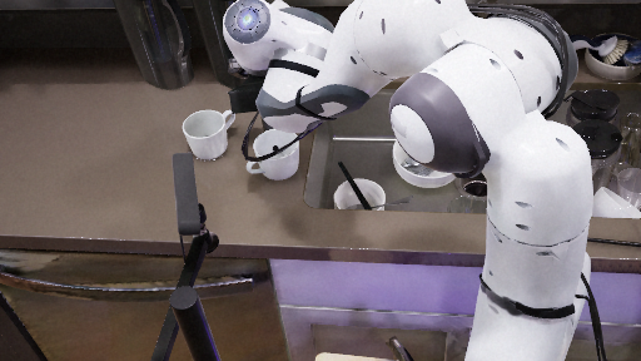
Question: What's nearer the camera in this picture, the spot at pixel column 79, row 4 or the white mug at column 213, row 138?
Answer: the white mug at column 213, row 138

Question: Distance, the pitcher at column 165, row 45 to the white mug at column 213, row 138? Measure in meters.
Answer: 0.28 m

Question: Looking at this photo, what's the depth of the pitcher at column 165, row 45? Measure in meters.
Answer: 1.51 m

